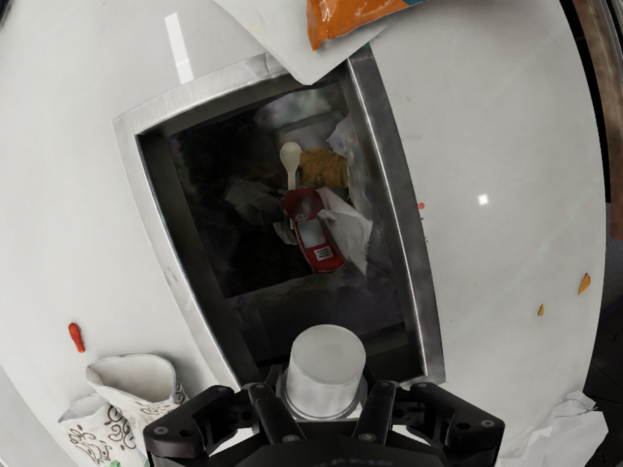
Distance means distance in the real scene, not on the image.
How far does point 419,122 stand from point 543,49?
0.141 metres

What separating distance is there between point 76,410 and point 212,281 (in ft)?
0.799

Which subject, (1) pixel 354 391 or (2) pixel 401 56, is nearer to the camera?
(1) pixel 354 391

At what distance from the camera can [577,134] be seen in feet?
0.610

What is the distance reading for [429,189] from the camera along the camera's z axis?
0.647 feet

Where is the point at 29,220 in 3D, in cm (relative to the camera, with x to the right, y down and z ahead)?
(-25.5, -1.1, 19.8)

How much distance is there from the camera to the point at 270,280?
0.584 meters

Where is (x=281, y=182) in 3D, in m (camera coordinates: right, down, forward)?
(-0.054, -0.089, 0.539)

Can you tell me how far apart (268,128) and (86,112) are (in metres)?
0.359

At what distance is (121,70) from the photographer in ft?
0.569

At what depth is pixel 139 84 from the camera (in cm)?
17.7

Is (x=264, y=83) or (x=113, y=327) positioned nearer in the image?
(x=264, y=83)

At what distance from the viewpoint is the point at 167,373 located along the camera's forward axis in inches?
8.70

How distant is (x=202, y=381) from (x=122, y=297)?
97 mm

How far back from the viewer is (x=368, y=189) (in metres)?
0.420

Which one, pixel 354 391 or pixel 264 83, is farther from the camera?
pixel 264 83

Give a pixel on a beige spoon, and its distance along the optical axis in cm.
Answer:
[290,163], 48.5 cm

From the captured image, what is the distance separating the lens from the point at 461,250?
0.682 feet
